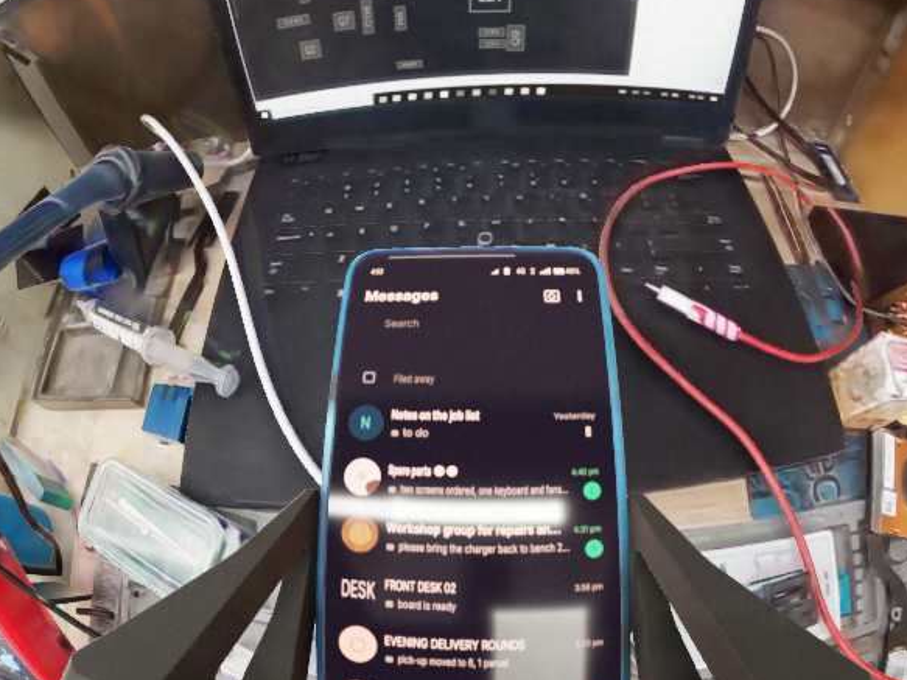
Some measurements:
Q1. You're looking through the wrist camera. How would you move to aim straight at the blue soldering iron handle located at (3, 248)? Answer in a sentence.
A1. Move 172 millimetres left and 69 millimetres up.

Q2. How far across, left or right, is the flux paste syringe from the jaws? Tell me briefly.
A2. Close to 193 millimetres left.

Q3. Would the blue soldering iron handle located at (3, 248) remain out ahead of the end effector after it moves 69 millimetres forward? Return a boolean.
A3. false

